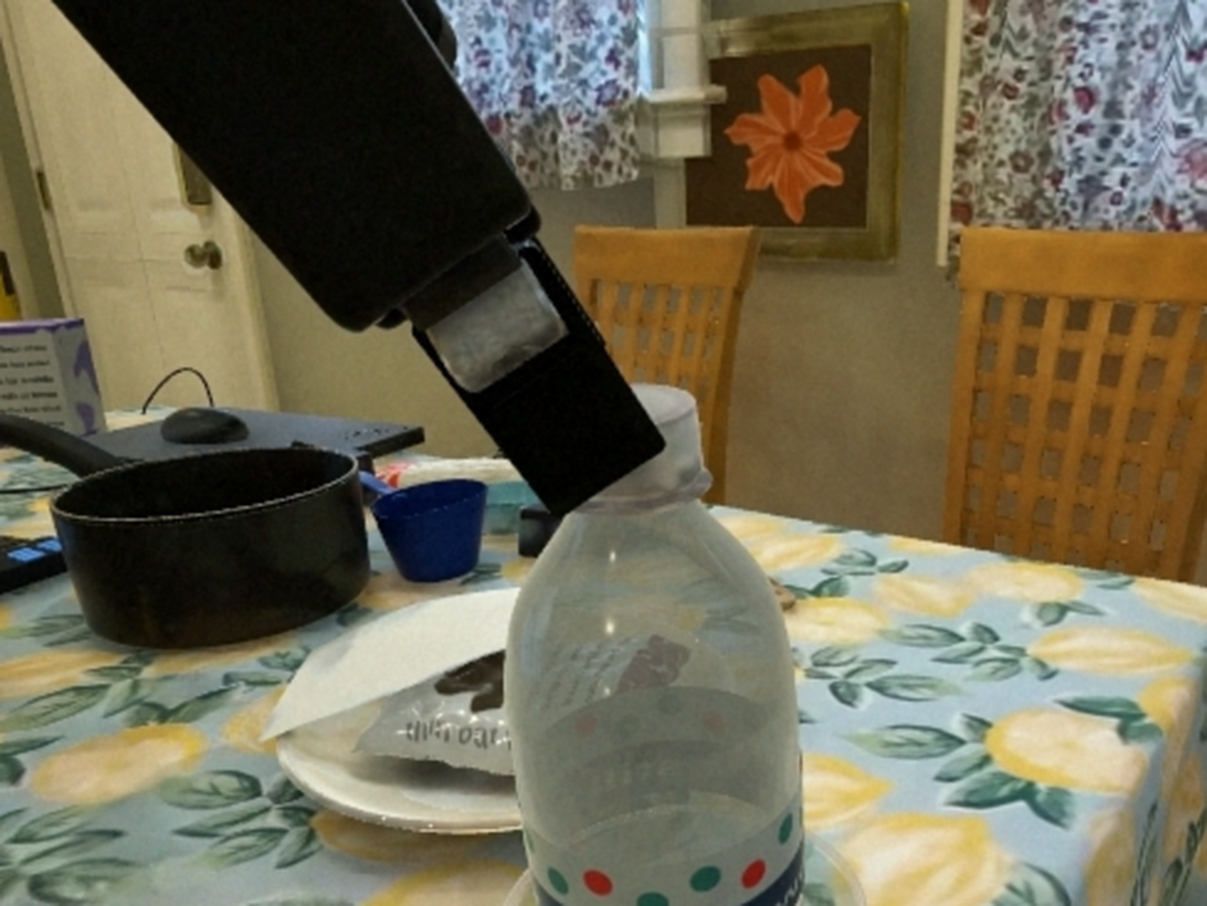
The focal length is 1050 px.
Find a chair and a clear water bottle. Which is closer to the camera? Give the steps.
Chair: pixel (1148, 270), depth ≈ 130.6 cm
Clear water bottle: pixel (598, 640), depth ≈ 19.8 cm
Compare the depths: 19.8 < 130.6
Closer to the camera: clear water bottle
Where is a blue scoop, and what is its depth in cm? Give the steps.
Pixel: (420, 529)
Edges: (377, 525), (481, 534)
Apparent span = √((481 − 377)² + (534 − 525)²) = 104 px
True span ≈ 7.1 cm
Depth = focal length × true span / apparent span = 1050 × 7.1 / 104 = 71.7 cm
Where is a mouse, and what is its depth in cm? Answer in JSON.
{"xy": [188, 418], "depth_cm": 109.6}
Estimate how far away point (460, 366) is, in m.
0.138
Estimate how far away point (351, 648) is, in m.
0.522
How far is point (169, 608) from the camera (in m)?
0.630
